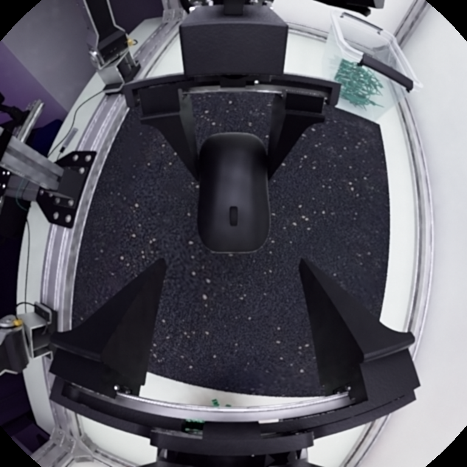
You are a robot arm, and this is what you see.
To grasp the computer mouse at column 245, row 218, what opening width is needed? 5.9 cm
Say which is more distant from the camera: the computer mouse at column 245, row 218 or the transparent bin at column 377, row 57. the transparent bin
